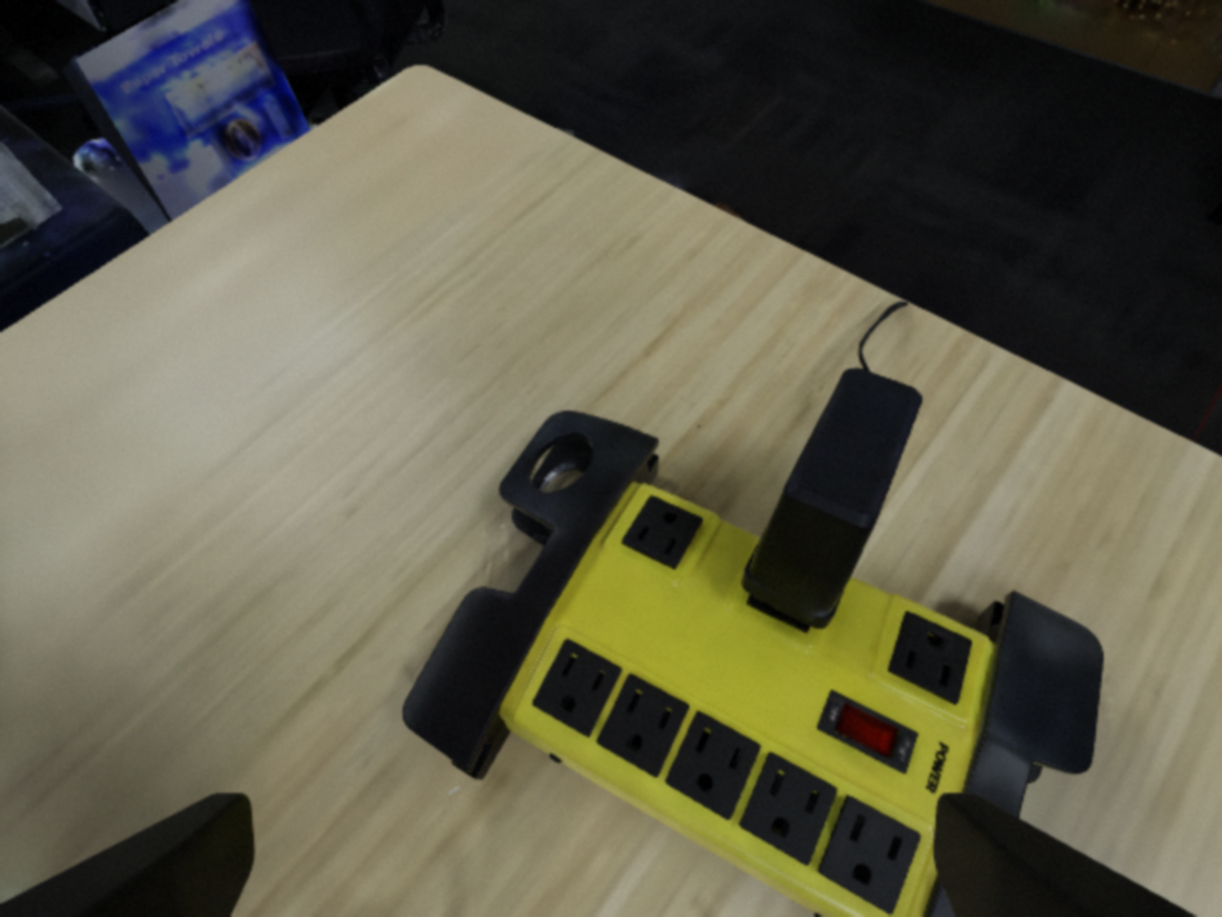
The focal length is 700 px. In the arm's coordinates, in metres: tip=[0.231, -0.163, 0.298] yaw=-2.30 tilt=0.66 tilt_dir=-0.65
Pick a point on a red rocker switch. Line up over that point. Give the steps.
Red rocker switch: at (886, 738)
Spot straight below the gripper: (640, 844)
Offset right in the image: about 0.090 m
Offset up in the image: about 0.032 m
Image right, in the arm's axes = (cos(yaw), sin(yaw)) = (cos(-2.30), sin(-2.30)) = (-0.666, -0.746)
Image up, in the arm's axes = (-sin(yaw), cos(yaw)) = (0.746, -0.666)
Move = offset right * image right + offset up * image up = 0.090 * (-0.666, -0.746) + 0.032 * (0.746, -0.666) = (-0.036, -0.088) m
Goal = tip + move = (0.231, -0.163) + (-0.036, -0.088) = (0.195, -0.251) m
Distance to move = sqrt((-0.036)^2 + (-0.088)^2) = 0.095 m
Lined up to begin with (within 0.02 m)? 0.095 >= 0.02, so no
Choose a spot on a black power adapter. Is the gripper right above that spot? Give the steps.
Black power adapter: at (827, 551)
Spot straight below the gripper: (640, 844)
Offset right in the image: about 0.066 m
Offset up in the image: about 0.083 m
Image right, in the arm's axes = (cos(yaw), sin(yaw)) = (cos(-2.30), sin(-2.30)) = (-0.666, -0.746)
Image up, in the arm's axes = (-sin(yaw), cos(yaw)) = (0.746, -0.666)
Move = offset right * image right + offset up * image up = 0.066 * (-0.666, -0.746) + 0.083 * (0.746, -0.666) = (0.018, -0.105) m
Goal = tip + move = (0.231, -0.163) + (0.018, -0.105) = (0.249, -0.268) m
Distance to move = sqrt(0.018^2 + (-0.105)^2) = 0.107 m
Lined up (within 0.02 m)? 0.107 >= 0.02, so no
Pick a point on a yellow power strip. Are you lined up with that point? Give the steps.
Yellow power strip: at (758, 767)
Spot straight below the gripper: (640, 844)
Offset right in the image: about 0.045 m
Offset up in the image: about 0.024 m
Image right, in the arm's axes = (cos(yaw), sin(yaw)) = (cos(-2.30), sin(-2.30)) = (-0.666, -0.746)
Image up, in the arm's axes = (-sin(yaw), cos(yaw)) = (0.746, -0.666)
Move = offset right * image right + offset up * image up = 0.045 * (-0.666, -0.746) + 0.024 * (0.746, -0.666) = (-0.012, -0.050) m
Goal = tip + move = (0.231, -0.163) + (-0.012, -0.050) = (0.219, -0.213) m
Distance to move = sqrt((-0.012)^2 + (-0.050)^2) = 0.051 m
Lined up (within 0.02 m)? 0.051 >= 0.02, so no
